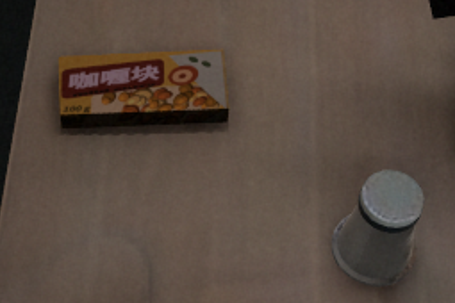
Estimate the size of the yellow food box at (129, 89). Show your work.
Physical size ≈ 15.2 cm
Edge pixels: (59, 92), (227, 85)
Size in pixels = √((227 − 59)² + (92 − 85)²) = 168 px
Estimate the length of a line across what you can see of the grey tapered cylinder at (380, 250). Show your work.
Physical size ≈ 7.4 cm
Edge pixels: (333, 233), (413, 263)
Size in pixels = √((413 − 333)² + (263 − 233)²) = 85 px
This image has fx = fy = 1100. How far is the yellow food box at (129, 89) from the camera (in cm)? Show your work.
Distance = focal length × physical size / size in pixels = 1100 × 15.2 / 168 = 99.5 cm
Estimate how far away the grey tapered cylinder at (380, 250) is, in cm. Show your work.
Distance = focal length × physical size / size in pixels = 1100 × 7.4 / 85 = 95.8 cm
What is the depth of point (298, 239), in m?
0.957
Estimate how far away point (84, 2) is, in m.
1.077
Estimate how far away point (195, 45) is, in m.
1.064
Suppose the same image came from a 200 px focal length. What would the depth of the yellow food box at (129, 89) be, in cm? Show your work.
Distance = focal length × physical size / size in pixels = 200 × 15.2 / 168 = 18.1 cm
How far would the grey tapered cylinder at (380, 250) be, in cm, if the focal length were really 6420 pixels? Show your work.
Distance = focal length × physical size / size in pixels = 6420 × 7.4 / 85 = 558.9 cm
